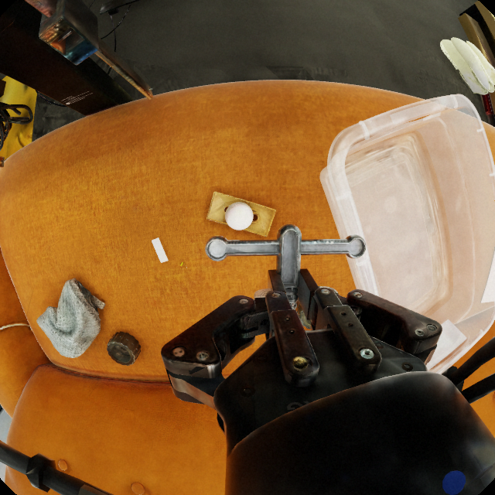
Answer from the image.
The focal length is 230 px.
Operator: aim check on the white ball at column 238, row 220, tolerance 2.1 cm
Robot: no
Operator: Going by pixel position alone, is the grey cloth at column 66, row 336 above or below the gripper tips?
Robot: below
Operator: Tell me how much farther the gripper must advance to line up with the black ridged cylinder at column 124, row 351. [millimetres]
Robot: 137
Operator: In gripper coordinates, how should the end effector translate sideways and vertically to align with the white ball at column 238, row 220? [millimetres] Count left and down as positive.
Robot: [38, -24]
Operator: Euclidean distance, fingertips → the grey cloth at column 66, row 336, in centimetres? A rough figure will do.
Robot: 37
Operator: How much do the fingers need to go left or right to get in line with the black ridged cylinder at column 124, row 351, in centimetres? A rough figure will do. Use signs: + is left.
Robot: 26
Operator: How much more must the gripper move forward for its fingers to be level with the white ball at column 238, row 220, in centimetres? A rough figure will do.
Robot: 13
